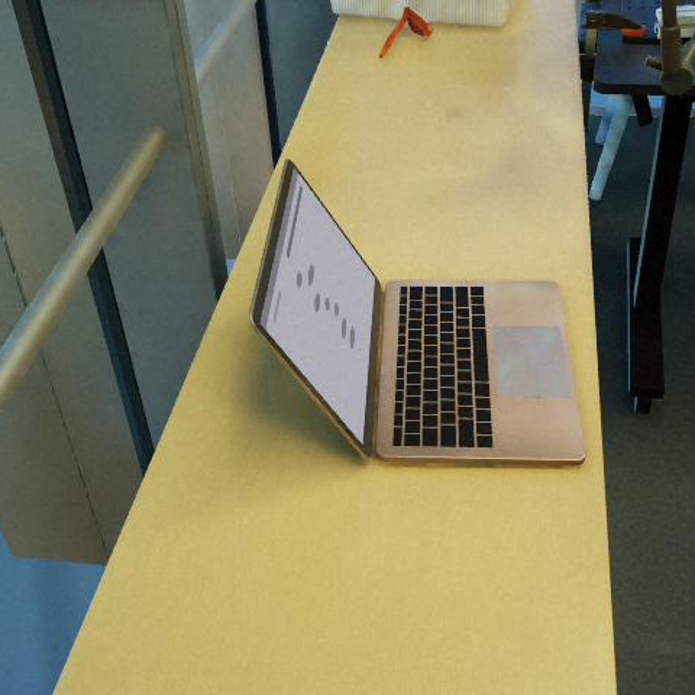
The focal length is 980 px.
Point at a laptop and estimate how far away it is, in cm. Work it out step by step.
Position in the image: (439, 384)
Opposite edges: (379, 370), (573, 373)
Size in the image = sqrt((573 - 379)**2 + (373 - 370)**2) = 194 px
Physical size ~ 21.3 cm
Distance from the camera = focal length * physical size / size in the image = 980 * 21.3 / 194 = 107.6 cm
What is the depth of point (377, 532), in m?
0.935
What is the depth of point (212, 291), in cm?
139.1
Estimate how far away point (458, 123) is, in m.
1.566
